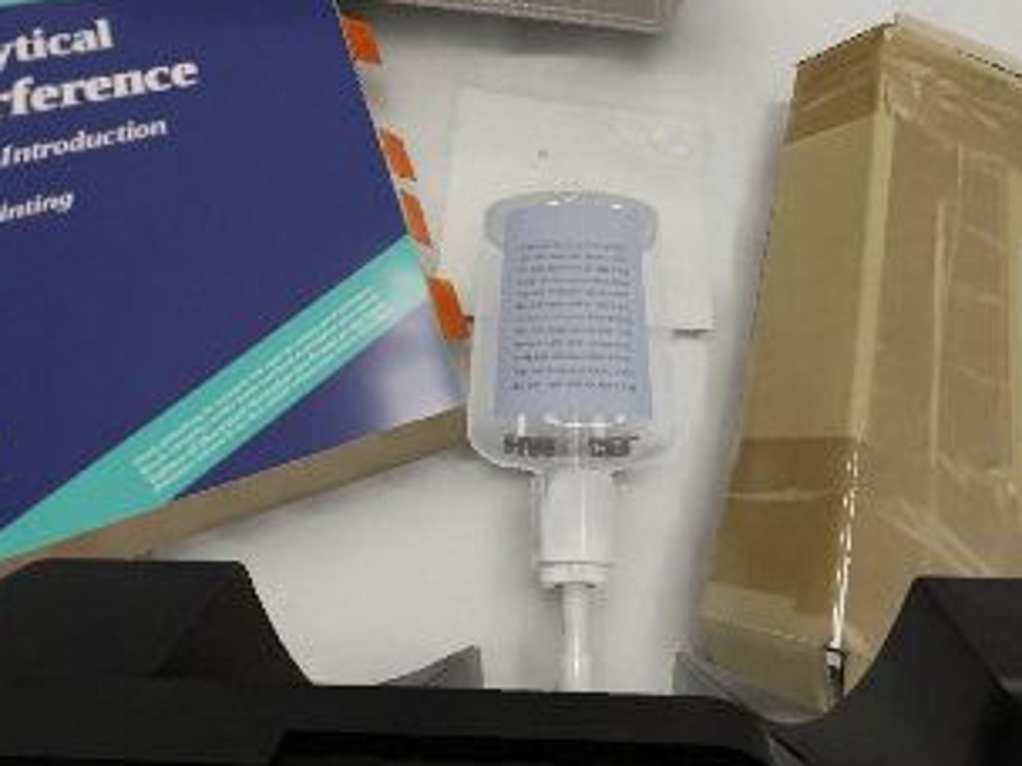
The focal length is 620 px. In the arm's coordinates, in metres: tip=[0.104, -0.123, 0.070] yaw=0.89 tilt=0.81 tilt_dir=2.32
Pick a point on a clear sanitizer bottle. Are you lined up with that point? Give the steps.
Clear sanitizer bottle: at (583, 364)
Spot straight below the gripper: (548, 643)
Gap right in the picture: about 0.005 m
Gap up in the picture: about 0.085 m
Picture right, in the arm's axes = (cos(yaw), sin(yaw)) = (cos(0.89), sin(0.89)) = (0.629, 0.777)
Picture up, in the arm's axes = (-sin(yaw), cos(yaw)) = (-0.777, 0.629)
Move = gap right * picture right + gap up * picture up = 0.005 * (0.629, 0.777) + 0.085 * (-0.777, 0.629) = (-0.063, 0.057) m
Goal = tip + move = (0.104, -0.123) + (-0.063, 0.057) = (0.041, -0.066) m
Distance to move = sqrt((-0.063)^2 + 0.057^2) = 0.085 m
Lined up (within 0.02 m)? 0.085 >= 0.02, so no
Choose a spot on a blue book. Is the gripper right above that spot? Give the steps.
Blue book: at (200, 230)
Spot straight below the gripper: (548, 643)
Gap right in the picture: about -0.127 m
Gap up in the picture: about 0.127 m
Picture right, in the arm's axes = (cos(yaw), sin(yaw)) = (cos(0.89), sin(0.89)) = (0.629, 0.777)
Picture up, in the arm's axes = (-sin(yaw), cos(yaw)) = (-0.777, 0.629)
Move = gap right * picture right + gap up * picture up = -0.127 * (0.629, 0.777) + 0.127 * (-0.777, 0.629) = (-0.179, -0.019) m
Goal = tip + move = (0.104, -0.123) + (-0.179, -0.019) = (-0.075, -0.142) m
Distance to move = sqrt((-0.179)^2 + (-0.019)^2) = 0.180 m
Lined up (within 0.02 m)? 0.180 >= 0.02, so no
